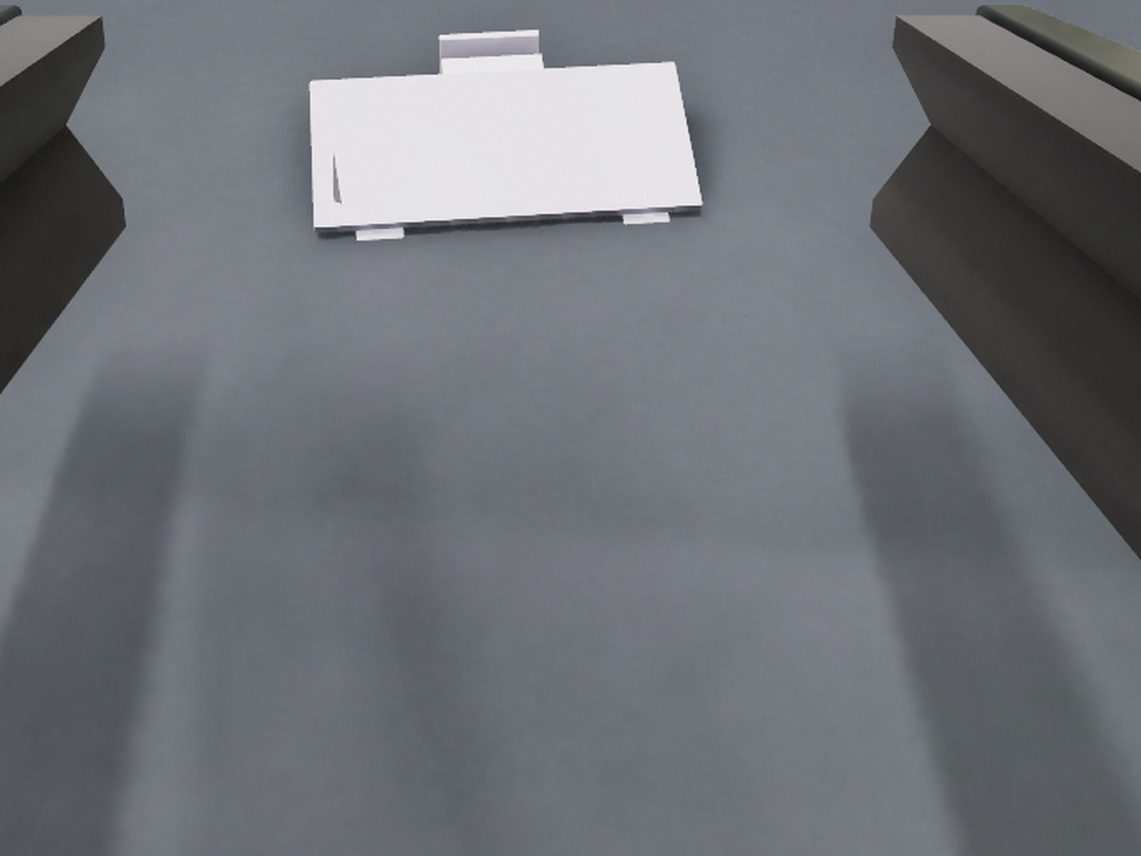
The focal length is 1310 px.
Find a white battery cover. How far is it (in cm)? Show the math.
Pixel: (483, 116)
Endpoints: (311, 143), (686, 120)
Span in pixels = √((686 - 311)² + (143 - 120)²) = 376 px
Actual span ≈ 4.9 cm
Depth = focal length · actual span / span in pixels = 1310 · 4.9 / 376 = 17.1 cm
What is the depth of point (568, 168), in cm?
17.0
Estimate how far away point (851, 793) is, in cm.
11.5
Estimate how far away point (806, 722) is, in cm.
12.0
